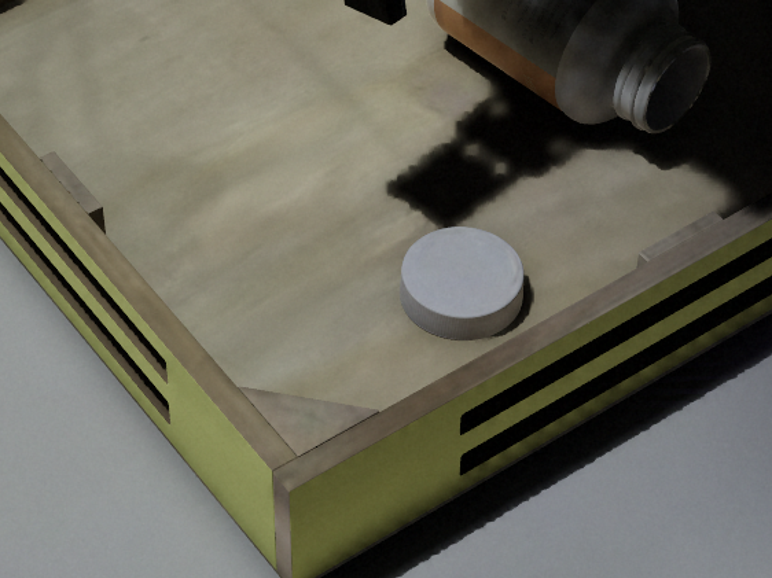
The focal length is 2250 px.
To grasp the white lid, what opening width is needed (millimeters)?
39
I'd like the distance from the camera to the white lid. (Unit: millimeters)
716
